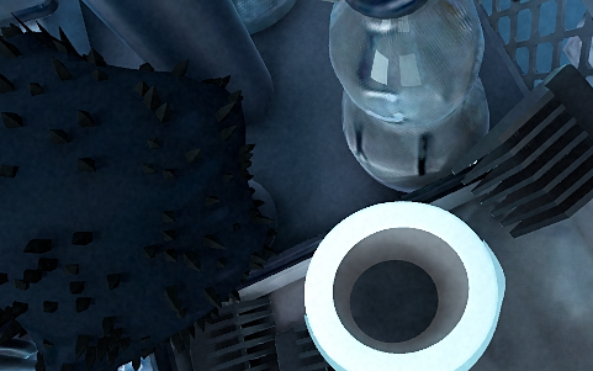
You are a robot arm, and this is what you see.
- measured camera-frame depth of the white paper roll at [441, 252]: 0.157 m
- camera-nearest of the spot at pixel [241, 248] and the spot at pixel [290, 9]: The spot at pixel [241, 248]
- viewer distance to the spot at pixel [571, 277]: 0.198 m
